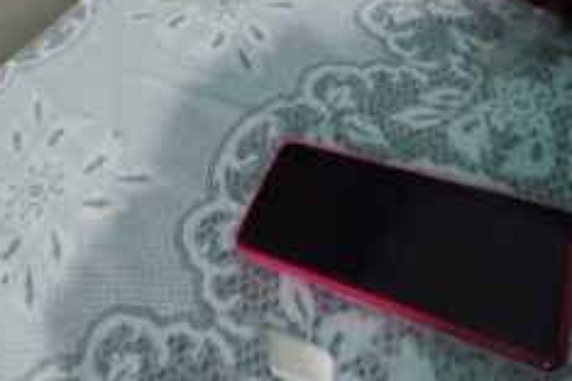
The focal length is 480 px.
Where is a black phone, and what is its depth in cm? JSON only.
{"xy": [372, 252], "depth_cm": 25.4}
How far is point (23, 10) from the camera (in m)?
0.455
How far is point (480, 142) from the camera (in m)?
0.292
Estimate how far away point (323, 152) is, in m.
0.298
